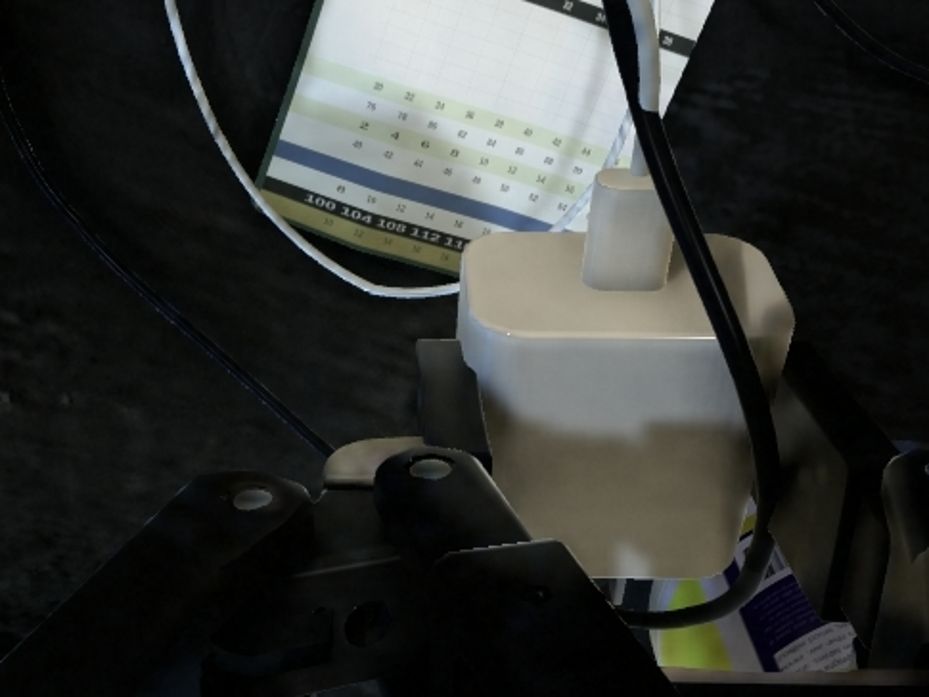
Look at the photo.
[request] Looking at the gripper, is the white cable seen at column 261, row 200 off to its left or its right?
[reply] left
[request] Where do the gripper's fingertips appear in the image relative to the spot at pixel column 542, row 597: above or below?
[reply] above
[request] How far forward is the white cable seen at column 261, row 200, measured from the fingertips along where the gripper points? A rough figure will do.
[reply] 16 centimetres
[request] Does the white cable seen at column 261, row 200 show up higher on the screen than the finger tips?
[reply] yes
